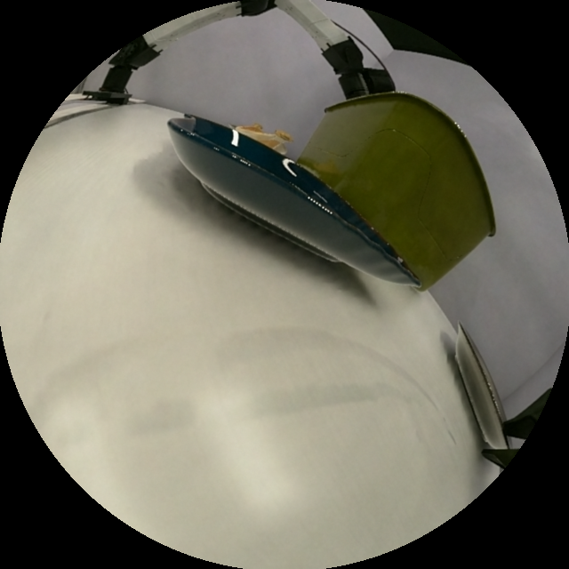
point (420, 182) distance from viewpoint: 0.137 meters
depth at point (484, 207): 0.141 meters
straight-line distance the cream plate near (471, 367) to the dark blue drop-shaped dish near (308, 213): 0.224 meters
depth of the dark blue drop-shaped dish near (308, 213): 0.069 meters
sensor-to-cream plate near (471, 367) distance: 0.126 meters
